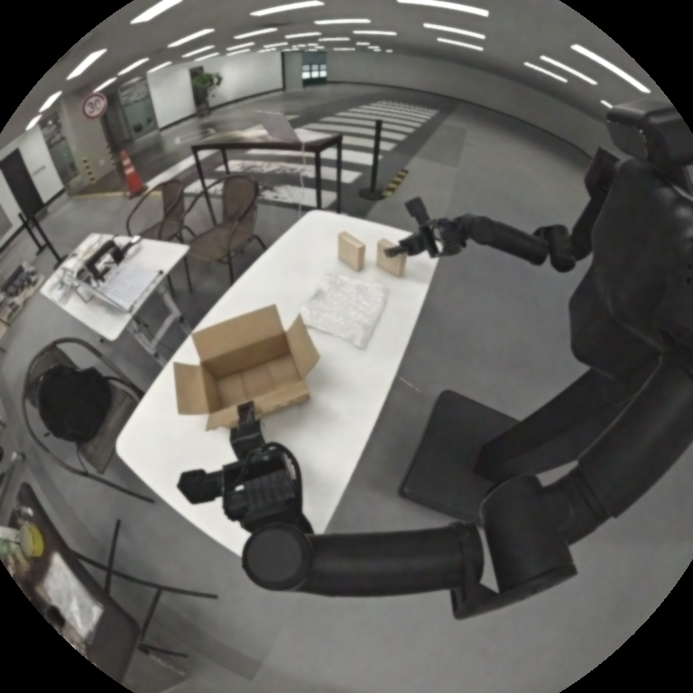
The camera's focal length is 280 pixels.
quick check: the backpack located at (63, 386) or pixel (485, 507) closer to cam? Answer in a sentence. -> From the camera's viewpoint, the closer of the backpack located at (63, 386) and pixel (485, 507) is pixel (485, 507).
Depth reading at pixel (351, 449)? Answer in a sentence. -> The picture puts pixel (351, 449) at a depth of 59 cm.
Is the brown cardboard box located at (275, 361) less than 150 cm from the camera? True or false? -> true
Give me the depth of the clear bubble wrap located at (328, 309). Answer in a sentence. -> The depth of the clear bubble wrap located at (328, 309) is 81 cm.
